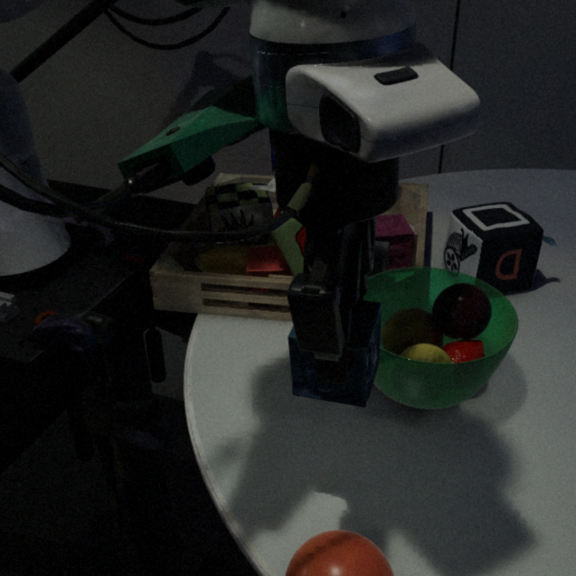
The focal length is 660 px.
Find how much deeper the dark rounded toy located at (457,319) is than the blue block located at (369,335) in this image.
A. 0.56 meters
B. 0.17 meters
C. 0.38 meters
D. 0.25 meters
B. 0.17 meters
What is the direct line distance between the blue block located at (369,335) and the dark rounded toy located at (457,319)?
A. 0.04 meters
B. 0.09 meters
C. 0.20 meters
C. 0.20 meters
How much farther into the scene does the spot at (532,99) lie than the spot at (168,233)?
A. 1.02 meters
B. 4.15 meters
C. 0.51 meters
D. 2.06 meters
A. 1.02 meters
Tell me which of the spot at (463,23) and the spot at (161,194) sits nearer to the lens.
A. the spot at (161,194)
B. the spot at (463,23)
B. the spot at (463,23)
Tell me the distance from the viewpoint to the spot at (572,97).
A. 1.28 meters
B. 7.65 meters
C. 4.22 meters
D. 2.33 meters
A. 1.28 meters
